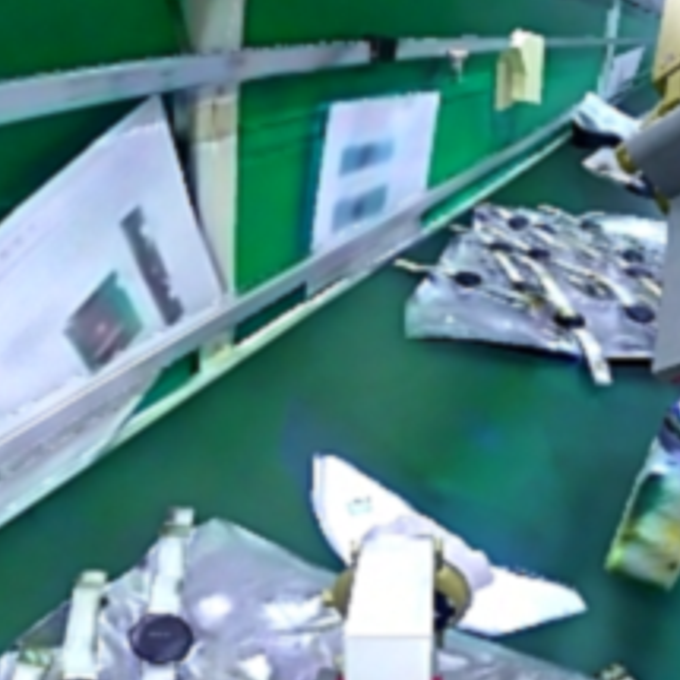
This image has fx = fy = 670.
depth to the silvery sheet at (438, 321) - 27 inches
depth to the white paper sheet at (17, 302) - 15 inches
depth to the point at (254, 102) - 22 inches
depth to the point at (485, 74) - 41 inches
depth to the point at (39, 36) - 14 inches
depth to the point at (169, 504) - 18 inches
